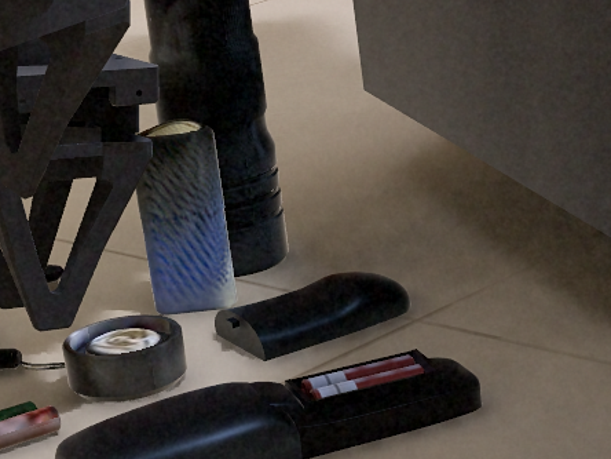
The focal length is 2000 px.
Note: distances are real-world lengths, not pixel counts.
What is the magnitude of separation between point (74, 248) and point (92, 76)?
157mm

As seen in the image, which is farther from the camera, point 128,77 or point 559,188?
point 559,188

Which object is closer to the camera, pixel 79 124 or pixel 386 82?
pixel 79 124

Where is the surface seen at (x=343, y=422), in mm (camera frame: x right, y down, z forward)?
(14, 70, 722)

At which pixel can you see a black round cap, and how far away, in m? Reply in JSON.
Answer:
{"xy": [101, 353], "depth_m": 0.804}

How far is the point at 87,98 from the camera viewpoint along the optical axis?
29.15 inches

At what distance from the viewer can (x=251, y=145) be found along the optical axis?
920mm

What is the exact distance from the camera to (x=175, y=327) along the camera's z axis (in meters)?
0.815

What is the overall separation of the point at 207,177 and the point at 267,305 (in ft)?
0.220

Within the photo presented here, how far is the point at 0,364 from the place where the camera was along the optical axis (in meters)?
0.846

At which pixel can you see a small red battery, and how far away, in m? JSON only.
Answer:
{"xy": [37, 426], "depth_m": 0.767}

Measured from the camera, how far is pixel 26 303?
0.745 meters

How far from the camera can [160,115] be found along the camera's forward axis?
3.028 ft

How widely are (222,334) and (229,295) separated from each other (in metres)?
0.038

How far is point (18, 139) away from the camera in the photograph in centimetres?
63.5

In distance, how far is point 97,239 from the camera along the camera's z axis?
0.747 metres

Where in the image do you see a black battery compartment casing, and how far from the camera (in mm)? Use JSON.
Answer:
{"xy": [328, 415], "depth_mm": 725}

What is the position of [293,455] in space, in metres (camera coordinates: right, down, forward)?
(-0.004, 0.081, 0.718)

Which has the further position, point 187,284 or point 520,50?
point 187,284
